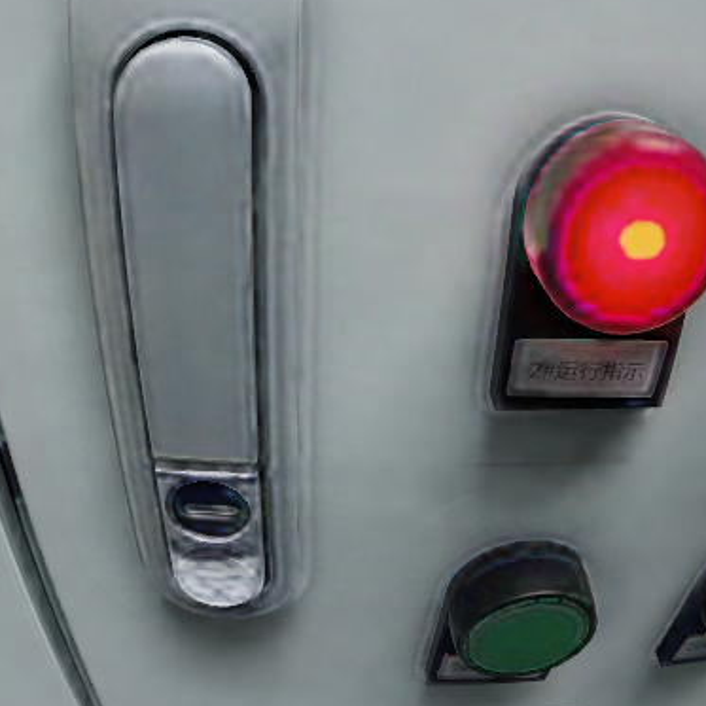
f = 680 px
Quick one: point x=131, y=409 nearer the lens than point x=292, y=635?
=> Yep.
How long would a straight line from point x=265, y=559 to point x=547, y=525 be? (Unit: millimeters)
=> 54 mm.
Camera distance of point x=265, y=559? (Unit: millimeters)
=> 123 mm.
whats closer to the camera point x=547, y=525 or point x=642, y=322
=> Point x=642, y=322.
Give the 3D distance separating point x=326, y=650 and point x=623, y=17. (Unit: millimeters)
=> 136 mm.
If you measured from the camera, how much farther would point x=326, y=650 be than point x=623, y=17? (Unit: millimeters)
=> 64 mm.
Please estimate how far point x=131, y=409 lies from point x=642, y=322. (Unit: millimeters)
=> 77 mm.
